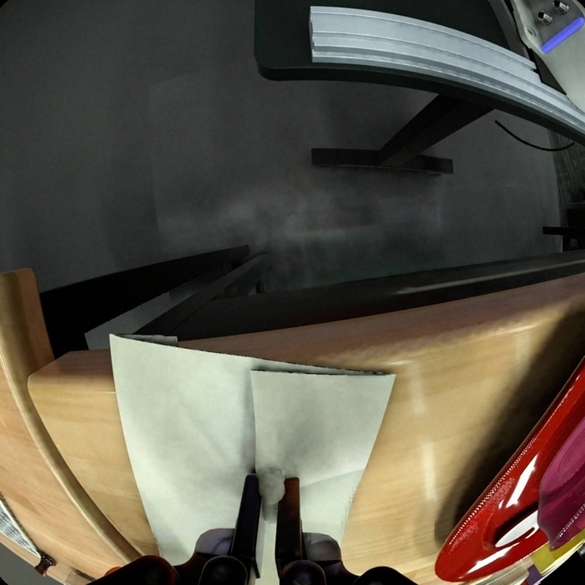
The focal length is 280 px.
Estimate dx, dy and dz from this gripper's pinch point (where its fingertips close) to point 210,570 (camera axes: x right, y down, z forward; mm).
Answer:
(-14, -5, -47)

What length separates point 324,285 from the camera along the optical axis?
259 mm

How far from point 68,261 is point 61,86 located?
1008 mm

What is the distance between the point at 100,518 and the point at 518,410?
271mm

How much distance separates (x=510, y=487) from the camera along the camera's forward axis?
0.08m

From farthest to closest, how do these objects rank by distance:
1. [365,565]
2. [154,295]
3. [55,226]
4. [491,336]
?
[55,226] → [154,295] → [365,565] → [491,336]

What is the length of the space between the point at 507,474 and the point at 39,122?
6.463ft

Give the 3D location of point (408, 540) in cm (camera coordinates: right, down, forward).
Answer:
(7.0, 14.9, 11.2)

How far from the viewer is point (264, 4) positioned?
0.17 metres

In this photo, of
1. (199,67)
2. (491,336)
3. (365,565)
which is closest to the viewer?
(491,336)

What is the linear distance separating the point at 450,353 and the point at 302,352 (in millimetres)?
53

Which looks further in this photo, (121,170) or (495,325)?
(121,170)

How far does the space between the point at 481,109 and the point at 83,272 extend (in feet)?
5.01

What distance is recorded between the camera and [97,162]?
3.165 ft

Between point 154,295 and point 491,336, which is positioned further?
point 154,295

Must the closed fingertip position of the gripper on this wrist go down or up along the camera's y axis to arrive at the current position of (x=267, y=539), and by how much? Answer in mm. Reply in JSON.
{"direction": "down", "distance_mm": 33}

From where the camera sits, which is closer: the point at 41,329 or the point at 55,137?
the point at 41,329

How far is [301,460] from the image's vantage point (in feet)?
0.28

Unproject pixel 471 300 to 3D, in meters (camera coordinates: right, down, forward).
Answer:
(0.087, 0.004, 0.118)

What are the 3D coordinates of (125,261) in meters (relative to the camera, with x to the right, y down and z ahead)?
(-0.716, -0.134, 1.055)

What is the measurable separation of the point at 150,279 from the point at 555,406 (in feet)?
1.14

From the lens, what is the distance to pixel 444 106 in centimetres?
42.0

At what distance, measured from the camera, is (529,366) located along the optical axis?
0.09 metres

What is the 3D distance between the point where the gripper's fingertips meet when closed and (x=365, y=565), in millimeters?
117

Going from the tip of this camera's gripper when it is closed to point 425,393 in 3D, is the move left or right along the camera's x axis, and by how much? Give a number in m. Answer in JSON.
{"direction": "right", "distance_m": 0.056}

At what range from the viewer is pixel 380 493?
0.10m

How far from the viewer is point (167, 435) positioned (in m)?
0.09
